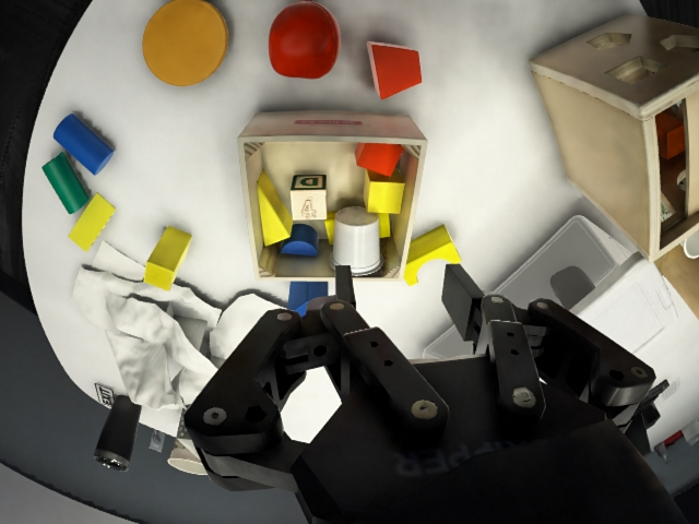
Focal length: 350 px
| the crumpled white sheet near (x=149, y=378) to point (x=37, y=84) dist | 1.137 meters. |
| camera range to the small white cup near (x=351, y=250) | 0.291 meters. |
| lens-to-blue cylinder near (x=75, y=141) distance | 0.234 meters. |
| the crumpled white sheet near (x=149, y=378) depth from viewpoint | 0.375 meters. |
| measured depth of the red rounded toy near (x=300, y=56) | 0.202 meters. |
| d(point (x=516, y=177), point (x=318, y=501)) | 0.336 meters. |
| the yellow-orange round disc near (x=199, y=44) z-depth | 0.209 meters. |
